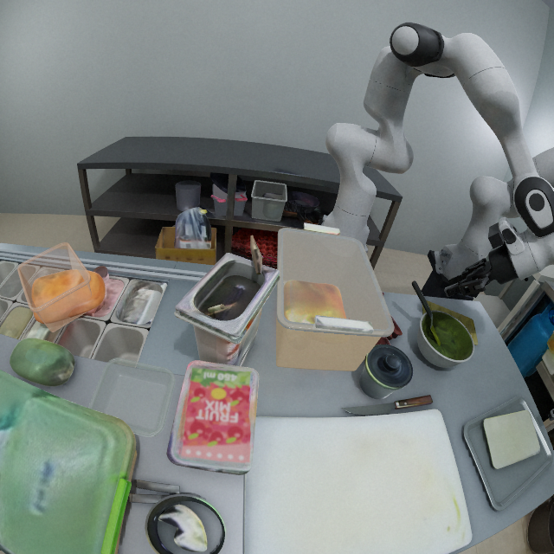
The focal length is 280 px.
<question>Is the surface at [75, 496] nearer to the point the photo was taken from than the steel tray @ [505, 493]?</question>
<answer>yes</answer>
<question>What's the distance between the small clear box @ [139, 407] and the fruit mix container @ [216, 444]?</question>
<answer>around 15.3 centimeters</answer>
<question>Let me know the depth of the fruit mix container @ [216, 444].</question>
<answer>around 33.1 centimeters</answer>
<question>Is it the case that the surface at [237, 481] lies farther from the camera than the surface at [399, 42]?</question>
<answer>no</answer>
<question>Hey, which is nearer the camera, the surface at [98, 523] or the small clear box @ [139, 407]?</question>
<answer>the surface at [98, 523]</answer>
